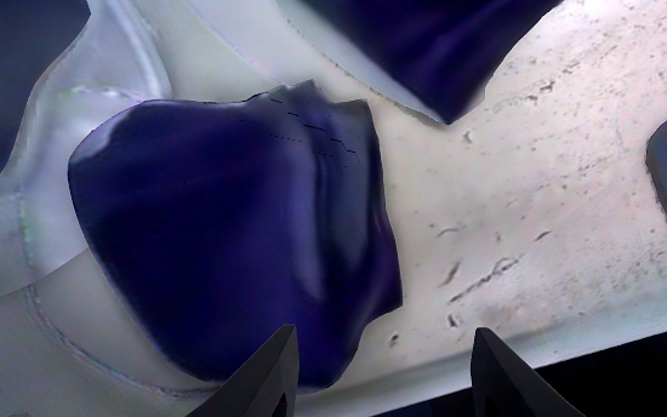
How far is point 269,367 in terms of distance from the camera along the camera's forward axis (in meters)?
0.082

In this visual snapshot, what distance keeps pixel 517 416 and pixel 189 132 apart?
0.825ft

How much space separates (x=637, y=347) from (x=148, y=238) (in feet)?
2.375

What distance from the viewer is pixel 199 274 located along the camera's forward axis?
29.8 centimetres

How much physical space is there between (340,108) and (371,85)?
2.8 cm

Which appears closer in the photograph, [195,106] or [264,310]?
[195,106]

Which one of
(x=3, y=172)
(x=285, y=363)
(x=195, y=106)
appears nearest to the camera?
(x=285, y=363)

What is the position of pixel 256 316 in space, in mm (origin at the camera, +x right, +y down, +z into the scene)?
(-50, 72, 299)

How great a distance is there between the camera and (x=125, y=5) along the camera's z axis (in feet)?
0.955

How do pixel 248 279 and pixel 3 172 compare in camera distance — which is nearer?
pixel 248 279

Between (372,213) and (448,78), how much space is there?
0.350 ft

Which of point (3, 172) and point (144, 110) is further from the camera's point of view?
point (3, 172)

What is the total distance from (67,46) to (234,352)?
22.8cm

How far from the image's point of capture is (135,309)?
32.4cm

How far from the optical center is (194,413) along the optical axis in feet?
0.225

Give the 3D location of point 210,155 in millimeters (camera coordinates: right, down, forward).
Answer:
(-75, -33, 279)

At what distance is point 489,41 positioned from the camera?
0.937ft

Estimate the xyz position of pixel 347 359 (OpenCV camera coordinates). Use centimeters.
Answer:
(1.1, 11.1, 32.3)

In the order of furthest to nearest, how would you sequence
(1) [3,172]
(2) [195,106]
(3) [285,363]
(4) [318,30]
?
(1) [3,172], (4) [318,30], (2) [195,106], (3) [285,363]

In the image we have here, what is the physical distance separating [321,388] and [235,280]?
4.00 inches

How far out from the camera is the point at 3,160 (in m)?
0.319

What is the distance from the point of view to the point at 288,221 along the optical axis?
0.925 feet

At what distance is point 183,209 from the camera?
0.947 ft
